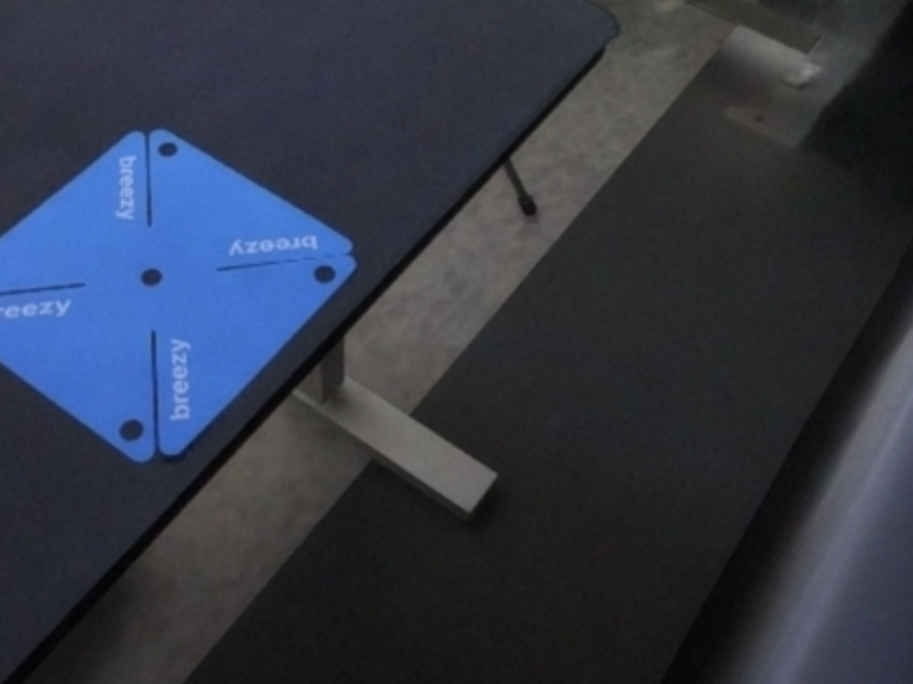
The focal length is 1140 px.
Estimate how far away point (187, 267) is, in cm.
76.6
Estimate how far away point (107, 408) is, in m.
0.69
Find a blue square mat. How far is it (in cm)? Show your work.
Position in the image: (195, 234)
Edge pixels: (39, 391), (242, 175)
Size in pixels = √((242 − 39)² + (391 − 175)²) = 296 px
Real size ≈ 20.8 cm
Depth = focal length × real size / size in pixels = 1140 × 20.8 / 296 = 80.1 cm
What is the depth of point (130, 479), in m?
0.67
